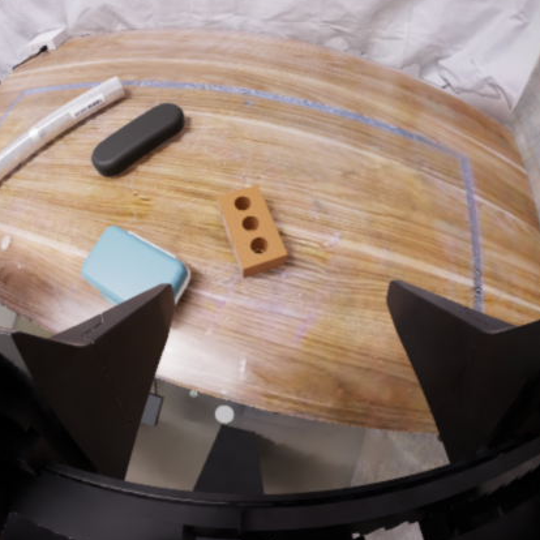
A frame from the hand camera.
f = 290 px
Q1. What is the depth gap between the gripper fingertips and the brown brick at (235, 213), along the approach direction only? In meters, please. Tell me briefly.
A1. 0.230 m.

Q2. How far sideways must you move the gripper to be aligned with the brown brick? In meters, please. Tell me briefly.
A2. Approximately 0.038 m left.

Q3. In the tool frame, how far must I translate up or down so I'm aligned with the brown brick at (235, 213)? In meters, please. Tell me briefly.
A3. The gripper should go 0.021 m down.

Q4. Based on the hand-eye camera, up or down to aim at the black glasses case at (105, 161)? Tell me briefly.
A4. Up, in the image.

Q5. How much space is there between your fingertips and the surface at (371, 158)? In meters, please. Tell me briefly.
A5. 0.392 m, roughly.

